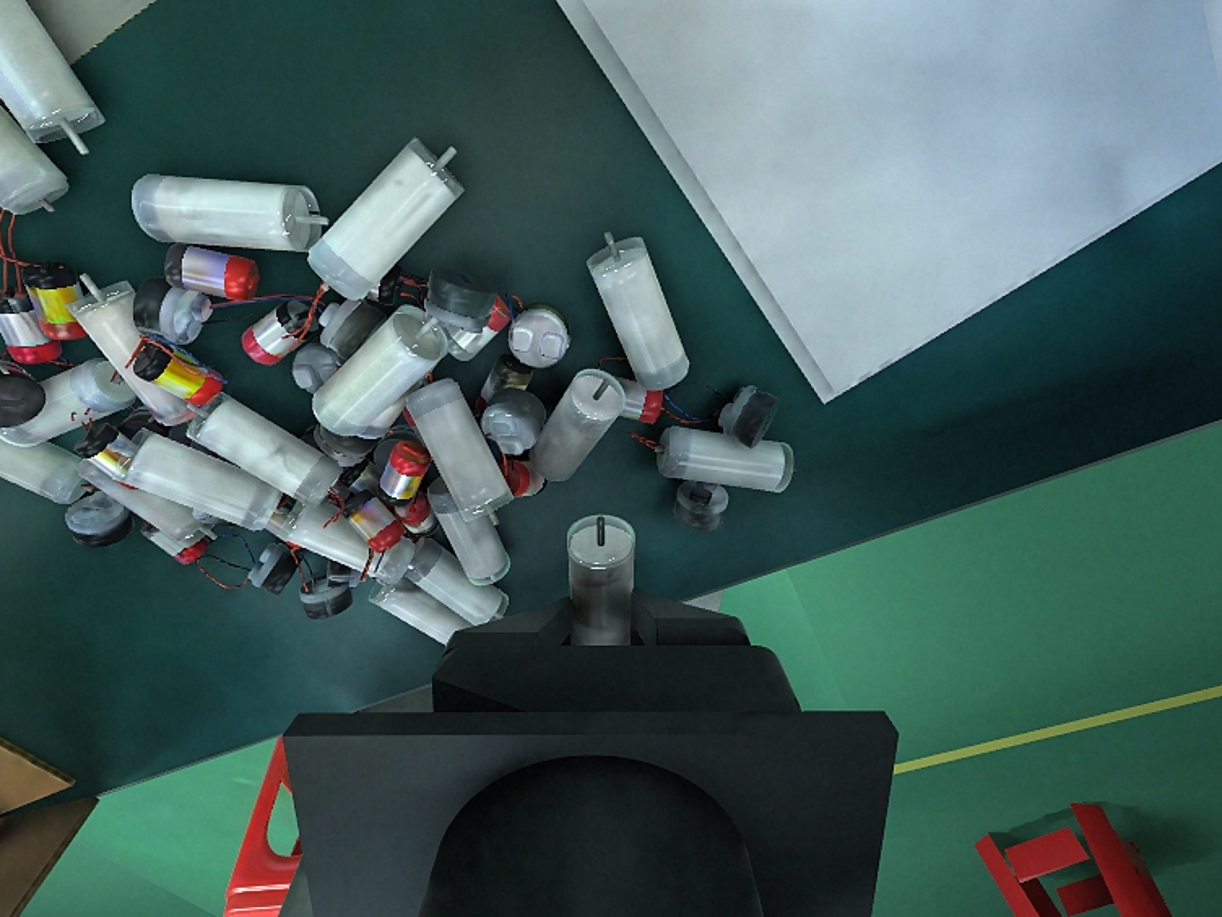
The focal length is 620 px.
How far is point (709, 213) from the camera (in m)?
0.211
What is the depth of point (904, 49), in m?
0.184
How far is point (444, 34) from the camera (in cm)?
18.6
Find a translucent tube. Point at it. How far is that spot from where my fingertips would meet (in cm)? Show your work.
Where the fingertips would meet: at (602, 610), depth ≈ 21.0 cm
Translucent tube: at (462, 443), depth ≈ 22.6 cm
Ahead = object depth - fingertip depth = 22.6 - 21.0 = 1.6 cm
Right of the fingertips ≈ -5.1 cm
Down from the fingertips ≈ -5.7 cm
Total distance = sqrt(ahead^2 + right^2 + down^2) = sqrt(1.6^2 + (-5.1)^2 + (-5.7)^2) = 7.8 cm
